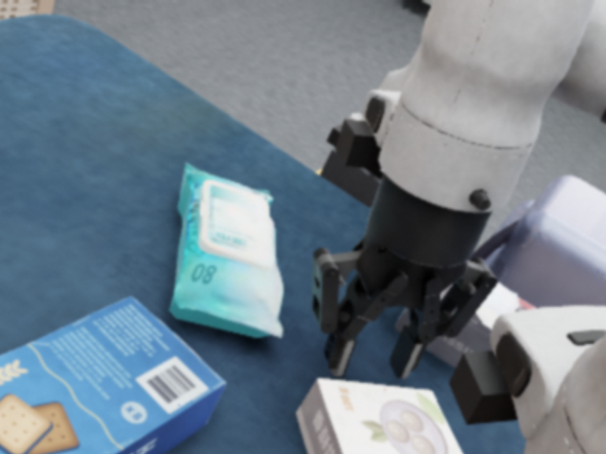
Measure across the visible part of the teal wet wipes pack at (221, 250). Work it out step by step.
Physical span: about 8.2 cm
Edge pixels: (178, 246), (275, 255)
Span in pixels = sqrt((275 - 178)^2 + (255 - 246)^2) = 97 px
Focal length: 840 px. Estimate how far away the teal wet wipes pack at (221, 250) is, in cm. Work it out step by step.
Depth = focal length * physical span / span in pixels = 840 * 8.2 / 97 = 71.0 cm
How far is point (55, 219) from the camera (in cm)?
71.9
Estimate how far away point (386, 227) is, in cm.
55.7
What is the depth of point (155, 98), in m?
0.95
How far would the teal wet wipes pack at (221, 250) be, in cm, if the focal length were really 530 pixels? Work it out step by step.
Depth = focal length * physical span / span in pixels = 530 * 8.2 / 97 = 44.8 cm
